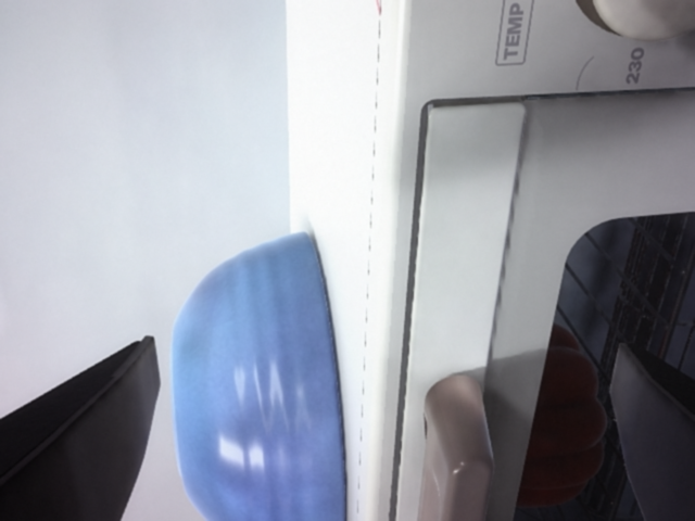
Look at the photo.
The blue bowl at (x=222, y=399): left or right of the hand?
Left
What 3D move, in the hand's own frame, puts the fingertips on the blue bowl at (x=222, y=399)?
5.3 cm to the left, 8.5 cm down, 10.6 cm forward
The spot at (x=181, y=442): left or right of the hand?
Left
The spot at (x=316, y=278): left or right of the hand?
Left
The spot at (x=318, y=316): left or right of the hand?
Left
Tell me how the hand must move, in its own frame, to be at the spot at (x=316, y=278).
2.2 cm to the left, 5.3 cm down, 13.6 cm forward
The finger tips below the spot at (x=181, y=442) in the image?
No
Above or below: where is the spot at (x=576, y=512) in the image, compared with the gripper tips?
Below
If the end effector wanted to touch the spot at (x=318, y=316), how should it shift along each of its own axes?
2.1 cm to the left, 6.0 cm down, 12.1 cm forward
